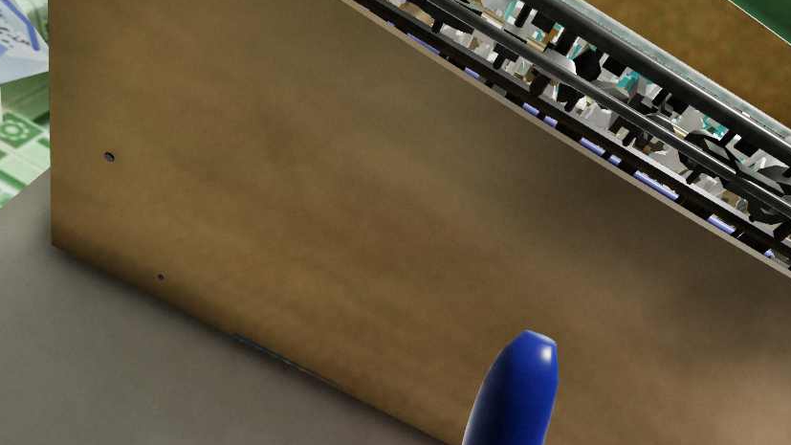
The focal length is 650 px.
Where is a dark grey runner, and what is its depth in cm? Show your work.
Location: (771, 204)
Edges: (611, 155), (667, 66)
Size in the image = sqrt((667 - 611)^2 + (155 - 66)^2) = 105 px
Actual size: about 2.6 cm
Depth = focal length * actual size / size in the image = 650 * 2.6 / 105 = 16.1 cm
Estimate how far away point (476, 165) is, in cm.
17.1
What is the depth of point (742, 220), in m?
0.175
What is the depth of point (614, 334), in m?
0.204
